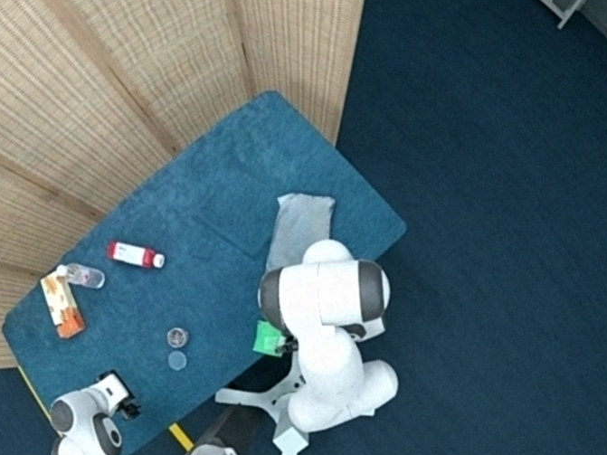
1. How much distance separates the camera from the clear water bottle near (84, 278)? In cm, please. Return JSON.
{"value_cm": 108}
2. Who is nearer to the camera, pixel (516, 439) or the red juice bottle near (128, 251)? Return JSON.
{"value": "red juice bottle near (128, 251)"}
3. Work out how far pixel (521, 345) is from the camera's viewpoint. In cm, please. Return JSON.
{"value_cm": 186}
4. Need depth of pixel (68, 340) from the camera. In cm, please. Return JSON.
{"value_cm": 116}
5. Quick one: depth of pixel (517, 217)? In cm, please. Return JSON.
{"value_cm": 202}
